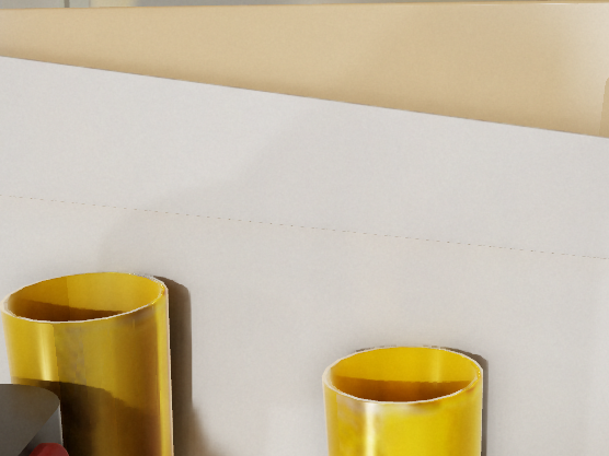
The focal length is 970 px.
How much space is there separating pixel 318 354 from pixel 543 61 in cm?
6.6

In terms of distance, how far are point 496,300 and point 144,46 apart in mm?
77

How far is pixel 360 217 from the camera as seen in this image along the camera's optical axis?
6.70 inches

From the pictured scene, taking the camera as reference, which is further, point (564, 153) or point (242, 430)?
point (242, 430)

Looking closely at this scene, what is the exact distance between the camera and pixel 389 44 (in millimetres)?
165

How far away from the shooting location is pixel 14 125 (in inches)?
7.34

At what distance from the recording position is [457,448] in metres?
0.150

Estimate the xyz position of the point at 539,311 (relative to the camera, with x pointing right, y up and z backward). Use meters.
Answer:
(0.040, -0.014, -0.164)

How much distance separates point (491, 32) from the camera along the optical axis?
159mm

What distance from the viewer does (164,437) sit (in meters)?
0.175

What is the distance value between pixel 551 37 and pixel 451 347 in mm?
56

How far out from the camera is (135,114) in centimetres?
17.9

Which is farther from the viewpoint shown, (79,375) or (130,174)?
(130,174)

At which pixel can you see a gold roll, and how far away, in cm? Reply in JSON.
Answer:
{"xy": [402, 404], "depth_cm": 14.6}

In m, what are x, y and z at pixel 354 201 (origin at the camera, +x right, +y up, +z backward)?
(0.009, 0.005, -0.170)

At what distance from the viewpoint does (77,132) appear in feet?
0.600

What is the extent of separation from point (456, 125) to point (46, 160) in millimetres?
77
